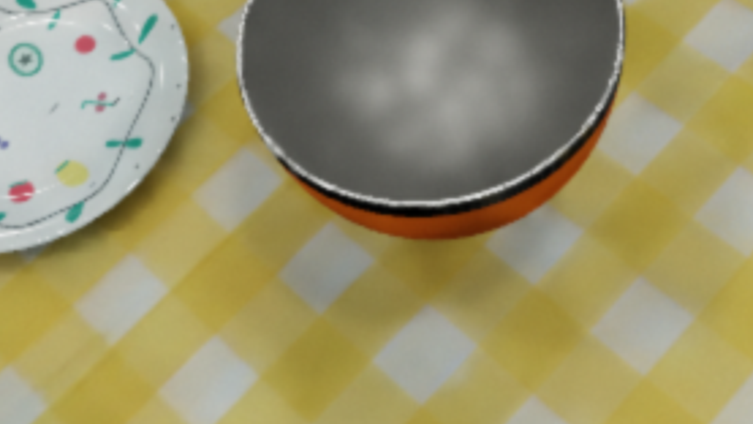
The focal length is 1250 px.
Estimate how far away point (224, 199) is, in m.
0.499
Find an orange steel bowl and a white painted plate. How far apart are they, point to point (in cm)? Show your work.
Orange steel bowl: at (526, 61), depth ≈ 44.3 cm
White painted plate: at (1, 69), depth ≈ 53.7 cm
Offset in the image plane ≈ 22.1 cm
Depth offset = 53.7 - 44.3 = 9.4 cm
Total distance = √(offset in the image plane² + depth offset²) = √(22.1² + 9.4²) = 24.0 cm
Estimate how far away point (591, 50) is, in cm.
41.7
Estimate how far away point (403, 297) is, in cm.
47.1
